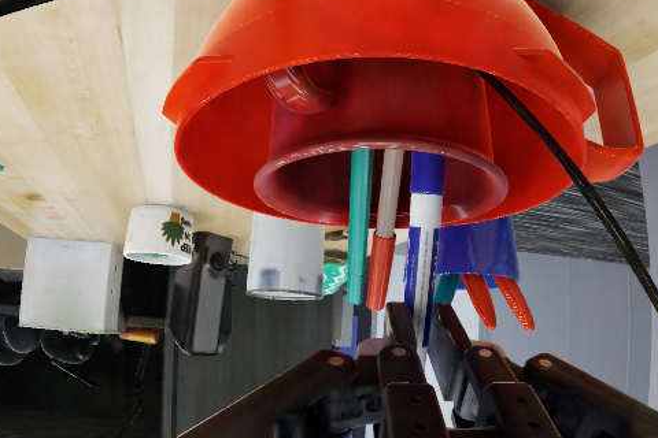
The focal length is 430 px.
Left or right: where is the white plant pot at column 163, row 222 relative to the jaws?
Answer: Left!
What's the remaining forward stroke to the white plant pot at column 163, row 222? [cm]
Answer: That'd be 27.6 cm.
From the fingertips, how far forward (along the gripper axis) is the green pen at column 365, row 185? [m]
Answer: Roughly 0.022 m.
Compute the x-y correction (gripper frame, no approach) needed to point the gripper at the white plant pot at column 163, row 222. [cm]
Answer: In the end effector's frame, pointing the fingers straight at the white plant pot at column 163, row 222 calls for a shift of 22.2 cm left and 1.6 cm down.
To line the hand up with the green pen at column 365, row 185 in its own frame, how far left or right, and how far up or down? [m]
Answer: The gripper should go 0.020 m left and 0.052 m up.
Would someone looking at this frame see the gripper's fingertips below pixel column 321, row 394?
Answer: No.
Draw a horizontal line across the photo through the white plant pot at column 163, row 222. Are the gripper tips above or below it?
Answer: The gripper tips appear below the white plant pot at column 163, row 222 in the photo.
